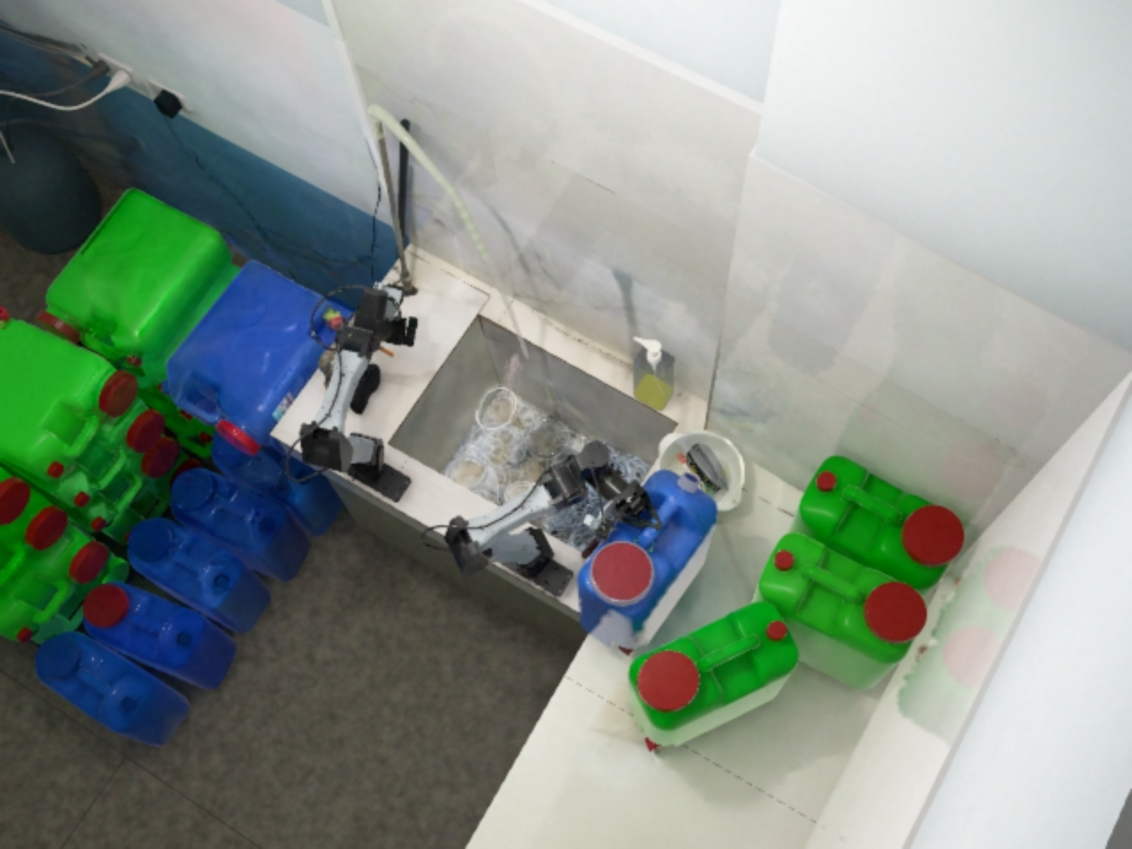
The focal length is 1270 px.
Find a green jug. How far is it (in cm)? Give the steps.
Pixel: (161, 264)
Edge pixels: (87, 346), (183, 214)
Size in pixels = sqrt((183 - 87)**2 + (346 - 214)**2) = 163 px
True size ~ 42.0 cm
Distance from the camera = focal length * true size / size in pixels = 1270 * 42.0 / 163 = 327.2 cm
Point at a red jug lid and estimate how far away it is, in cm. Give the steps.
Pixel: (616, 582)
Edge pixels: (592, 571), (650, 571)
Size in pixels = 650 - 592 = 58 px
True size ~ 11.4 cm
Distance from the camera = focal length * true size / size in pixels = 1270 * 11.4 / 58 = 249.6 cm
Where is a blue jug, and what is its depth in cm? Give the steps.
Pixel: (227, 351)
Edge pixels: (207, 424), (292, 281)
Size in pixels = sqrt((292 - 207)**2 + (424 - 281)**2) = 166 px
True size ~ 42.1 cm
Distance from the camera = focal length * true size / size in pixels = 1270 * 42.1 / 166 = 322.1 cm
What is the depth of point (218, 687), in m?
3.811
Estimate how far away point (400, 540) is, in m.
3.782
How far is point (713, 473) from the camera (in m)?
2.997
